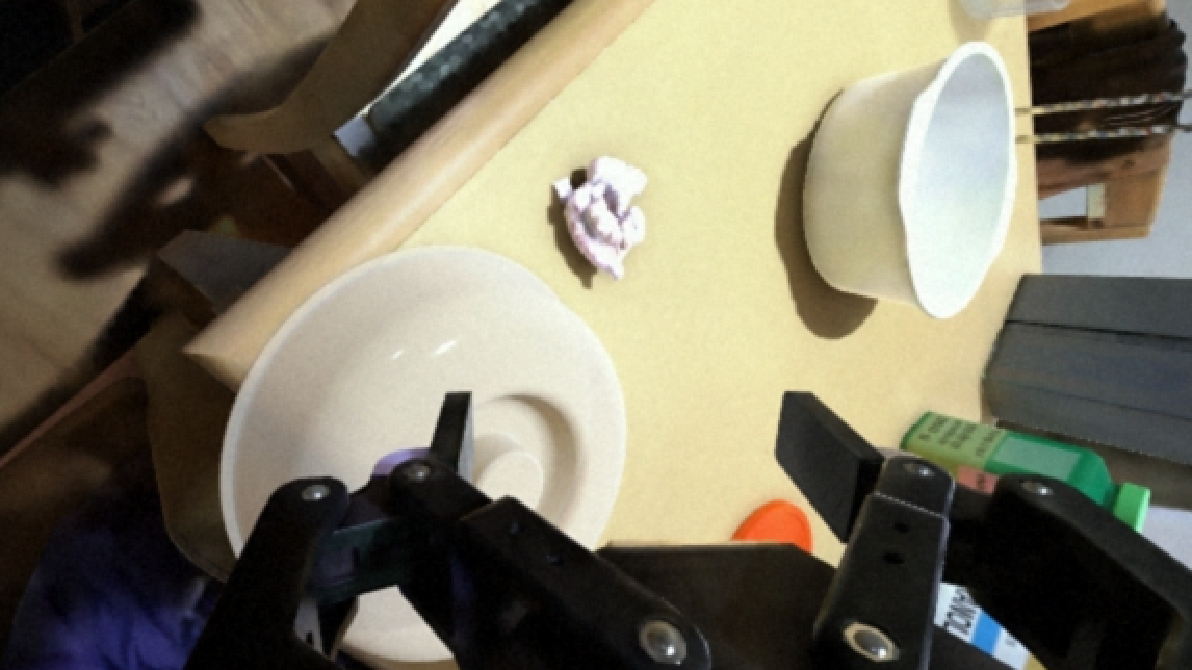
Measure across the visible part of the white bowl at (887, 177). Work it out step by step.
Real size ~ 17.6 cm
Edges: (887, 299), (935, 60)
Apparent size = sqrt((935 - 887)**2 + (299 - 60)**2) = 244 px
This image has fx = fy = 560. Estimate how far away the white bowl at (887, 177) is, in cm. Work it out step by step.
Depth = focal length * real size / apparent size = 560 * 17.6 / 244 = 40.4 cm
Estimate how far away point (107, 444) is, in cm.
49.3
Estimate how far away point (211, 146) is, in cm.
87.7
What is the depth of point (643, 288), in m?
0.366
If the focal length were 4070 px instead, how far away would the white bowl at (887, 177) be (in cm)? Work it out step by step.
Depth = focal length * real size / apparent size = 4070 * 17.6 / 244 = 293.6 cm
